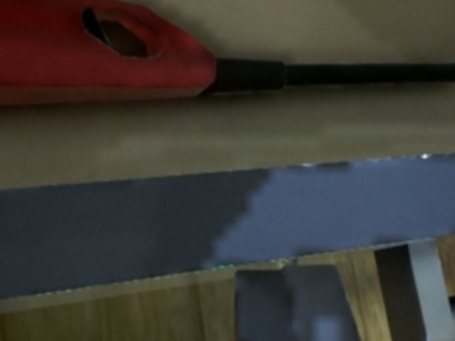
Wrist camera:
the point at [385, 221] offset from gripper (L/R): 0.030 metres to the right
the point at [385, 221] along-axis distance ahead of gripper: 0.072 metres
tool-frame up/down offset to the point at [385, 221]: 0.014 metres down
